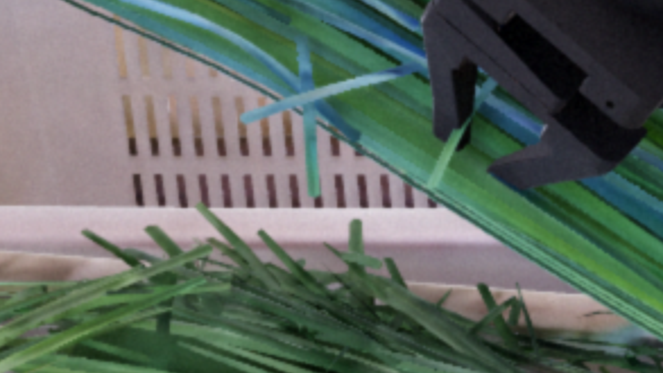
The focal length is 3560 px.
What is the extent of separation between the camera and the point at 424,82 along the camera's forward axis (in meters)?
1.021

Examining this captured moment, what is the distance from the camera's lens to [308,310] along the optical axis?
3.607 feet

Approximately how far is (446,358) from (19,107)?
682 millimetres

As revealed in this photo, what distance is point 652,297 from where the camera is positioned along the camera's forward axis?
99.6cm

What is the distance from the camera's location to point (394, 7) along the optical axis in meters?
1.027

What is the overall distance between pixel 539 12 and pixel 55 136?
82.3cm

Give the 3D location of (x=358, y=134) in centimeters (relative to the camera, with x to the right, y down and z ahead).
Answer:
(0.8, -1.5, 102.0)

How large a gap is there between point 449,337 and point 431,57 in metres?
0.145

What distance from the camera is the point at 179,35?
3.400ft

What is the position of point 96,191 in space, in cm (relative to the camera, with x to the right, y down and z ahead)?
(-11.6, 0.2, 175.3)

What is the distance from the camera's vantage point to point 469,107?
1002mm

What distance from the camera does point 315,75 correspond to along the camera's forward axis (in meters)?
1.020

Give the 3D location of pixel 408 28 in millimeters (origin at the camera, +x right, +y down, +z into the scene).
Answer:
(22, -45, 1019)

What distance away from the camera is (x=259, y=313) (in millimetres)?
1130

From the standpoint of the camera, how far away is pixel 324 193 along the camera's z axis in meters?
1.733
